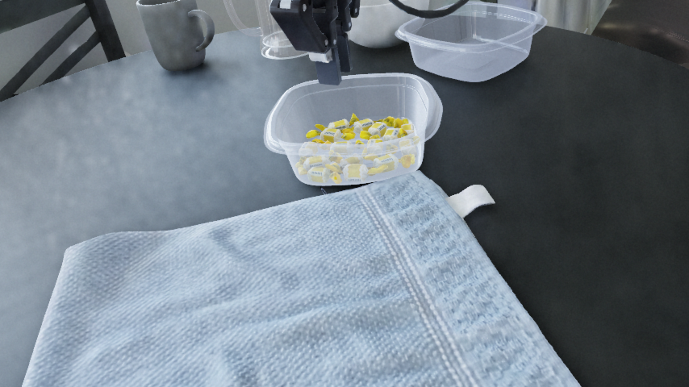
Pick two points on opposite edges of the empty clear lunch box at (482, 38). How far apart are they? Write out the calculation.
Real span ≈ 18.3 cm
Endpoints: (413, 60), (546, 20)
Span in the image = √((546 - 413)² + (60 - 20)²) = 139 px
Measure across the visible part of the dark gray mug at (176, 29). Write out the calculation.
Real span ≈ 10.6 cm
Endpoints: (148, 39), (211, 18)
Span in the image = √((211 - 148)² + (39 - 18)²) = 66 px
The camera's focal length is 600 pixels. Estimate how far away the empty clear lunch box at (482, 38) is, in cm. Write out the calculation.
Distance = focal length · real span / span in the image = 600 · 18.3 / 139 = 79.0 cm
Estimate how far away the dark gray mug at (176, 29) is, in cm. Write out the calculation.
Distance = focal length · real span / span in the image = 600 · 10.6 / 66 = 96.4 cm
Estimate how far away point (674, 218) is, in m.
0.486
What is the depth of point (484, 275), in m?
0.439
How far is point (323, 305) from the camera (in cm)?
43.1
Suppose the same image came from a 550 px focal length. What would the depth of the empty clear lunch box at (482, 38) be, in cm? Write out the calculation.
Distance = focal length · real span / span in the image = 550 · 18.3 / 139 = 72.4 cm
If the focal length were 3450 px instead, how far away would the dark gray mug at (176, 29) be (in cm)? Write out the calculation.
Distance = focal length · real span / span in the image = 3450 · 10.6 / 66 = 554.1 cm
